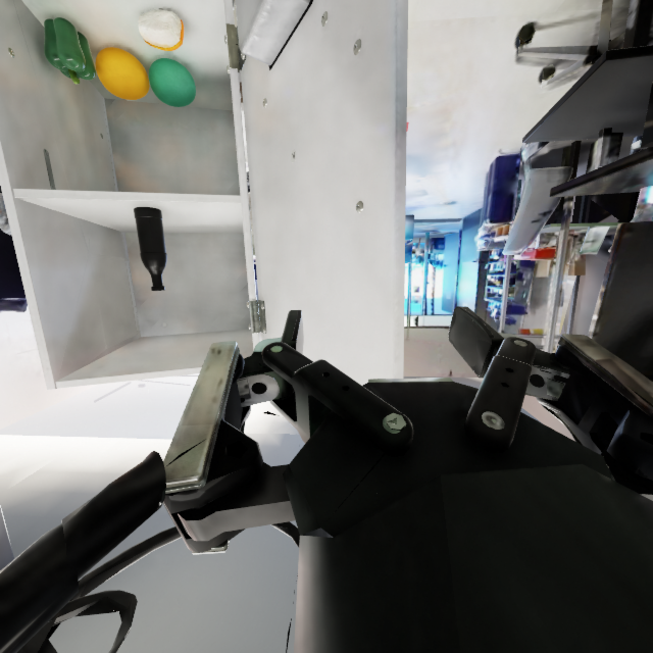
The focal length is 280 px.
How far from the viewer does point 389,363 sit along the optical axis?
0.636 ft

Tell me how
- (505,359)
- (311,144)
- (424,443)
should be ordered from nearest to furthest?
(424,443) < (505,359) < (311,144)

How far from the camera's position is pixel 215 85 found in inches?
19.88

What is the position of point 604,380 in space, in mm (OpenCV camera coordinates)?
(92, 18, 94)

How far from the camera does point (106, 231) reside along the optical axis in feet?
1.64

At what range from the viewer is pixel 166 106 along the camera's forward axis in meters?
0.56

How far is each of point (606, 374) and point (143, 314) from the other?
2.310 feet

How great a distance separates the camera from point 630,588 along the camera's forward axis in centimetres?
3.0

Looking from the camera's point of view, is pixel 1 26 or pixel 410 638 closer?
pixel 410 638

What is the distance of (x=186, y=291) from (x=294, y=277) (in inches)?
16.65

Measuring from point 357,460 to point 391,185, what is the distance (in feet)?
0.52

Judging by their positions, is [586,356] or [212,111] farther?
[212,111]

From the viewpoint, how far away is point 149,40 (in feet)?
1.23

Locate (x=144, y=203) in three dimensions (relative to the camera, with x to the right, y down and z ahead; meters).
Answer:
(-0.225, -0.152, 0.351)

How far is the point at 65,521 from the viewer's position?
43 mm

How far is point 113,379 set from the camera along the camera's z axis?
36.3 cm

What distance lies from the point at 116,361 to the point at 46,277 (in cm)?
14.1
